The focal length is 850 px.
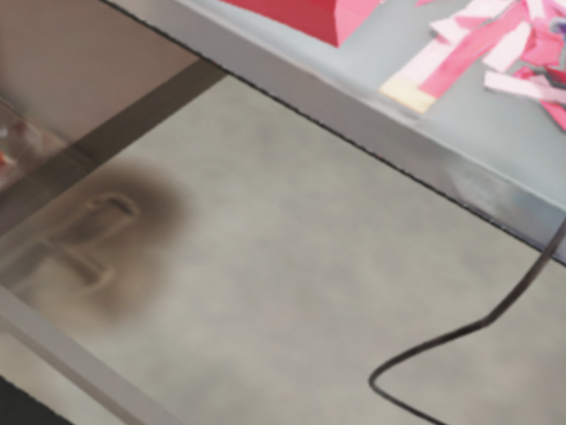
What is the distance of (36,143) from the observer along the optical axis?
99.5cm

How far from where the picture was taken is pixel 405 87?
397mm

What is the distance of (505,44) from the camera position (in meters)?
0.432

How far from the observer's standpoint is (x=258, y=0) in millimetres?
386

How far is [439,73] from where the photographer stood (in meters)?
0.409
